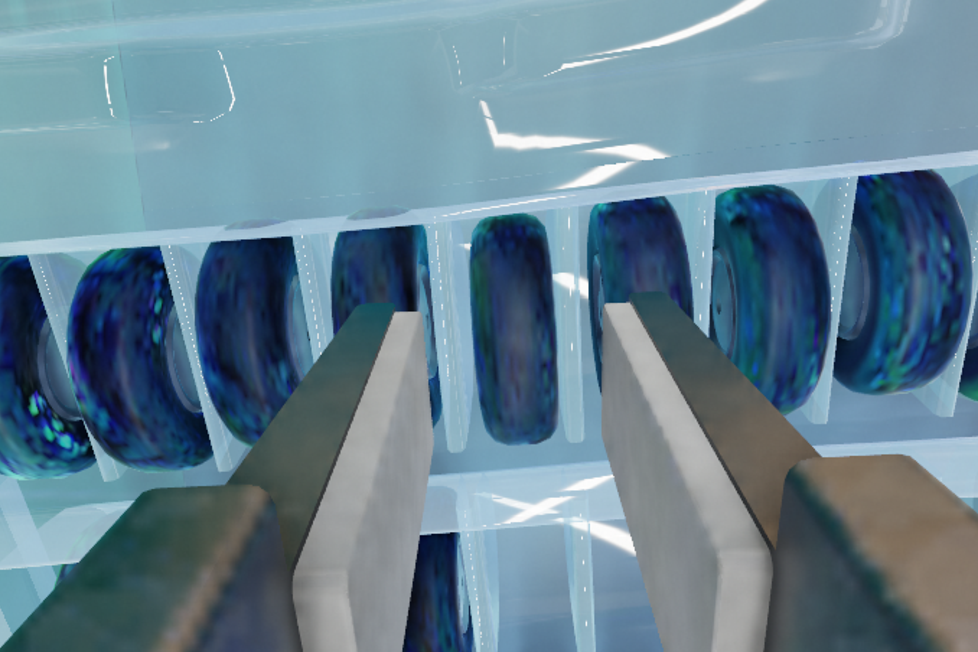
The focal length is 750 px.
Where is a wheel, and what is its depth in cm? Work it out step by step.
Pixel: (508, 342)
Edge pixels: (471, 332), (556, 326)
Apparent size = √((556 − 471)² + (332 − 326)²) = 85 px
Physical size ≈ 1.4 cm
Depth = focal length × physical size ÷ apparent size = 750 × 1.4 ÷ 85 = 12.4 cm
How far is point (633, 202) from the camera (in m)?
0.13
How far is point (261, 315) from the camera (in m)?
0.12
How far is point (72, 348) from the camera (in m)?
0.12
